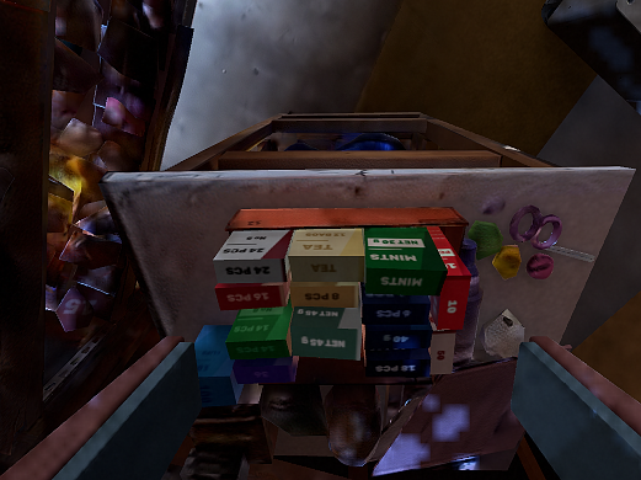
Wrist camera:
Q1. What planar nudge makes the fingers point straight at the shelving rack near (10, 78)?
A1. Left by 31.5 cm; up by 13.4 cm

Q2. What planar nudge makes the fingers point straight at the point at (270, 211)?
A2. Left by 7.2 cm; up by 1.1 cm

Q3. How far does the green faceted block sit to either side of the jaws?
A3. Right by 14.1 cm

Q4. How far should you strafe to line up with the point at (453, 232)?
A4. Right by 10.0 cm

Q5. Sideways adjustment for the point at (374, 282)?
A5. Right by 2.0 cm

Q6. In the approach direction, what's the distance between the fingertips and the green faceted block?
A6. 21.4 cm

